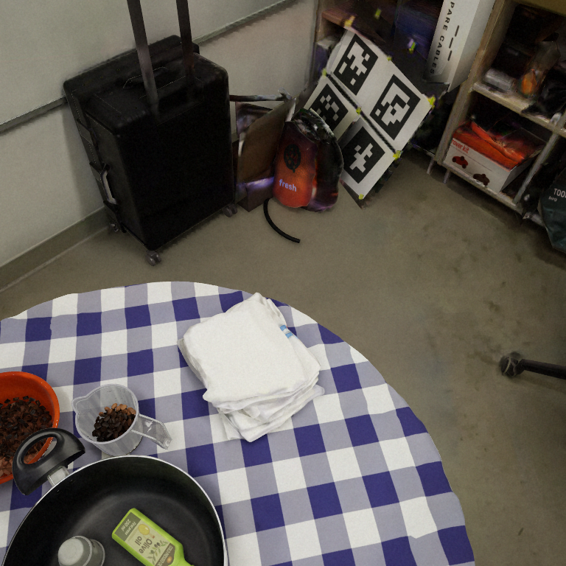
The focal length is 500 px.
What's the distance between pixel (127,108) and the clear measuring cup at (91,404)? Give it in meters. 0.95 m
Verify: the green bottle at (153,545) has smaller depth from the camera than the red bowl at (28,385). yes
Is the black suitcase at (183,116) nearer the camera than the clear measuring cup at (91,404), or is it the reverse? the clear measuring cup
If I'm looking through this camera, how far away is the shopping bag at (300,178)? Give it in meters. 1.82 m
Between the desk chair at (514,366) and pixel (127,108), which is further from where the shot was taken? the desk chair at (514,366)
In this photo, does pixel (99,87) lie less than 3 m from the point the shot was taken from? yes
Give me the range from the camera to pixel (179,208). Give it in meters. 1.73 m
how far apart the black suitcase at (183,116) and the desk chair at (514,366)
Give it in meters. 1.29 m
